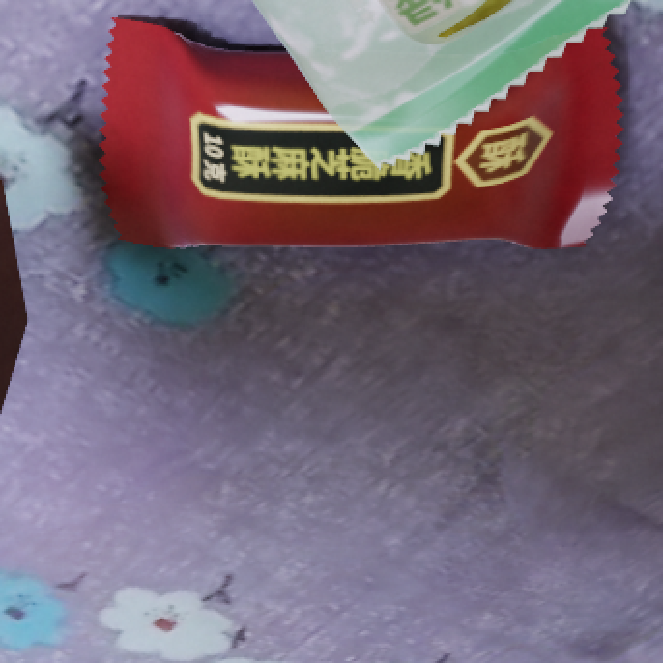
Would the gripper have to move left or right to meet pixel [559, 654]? Going by the photo, right.
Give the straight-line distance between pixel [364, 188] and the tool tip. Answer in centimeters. The gap is 0.9 cm.
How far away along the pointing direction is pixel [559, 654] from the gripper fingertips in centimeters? 2.6 cm or so.
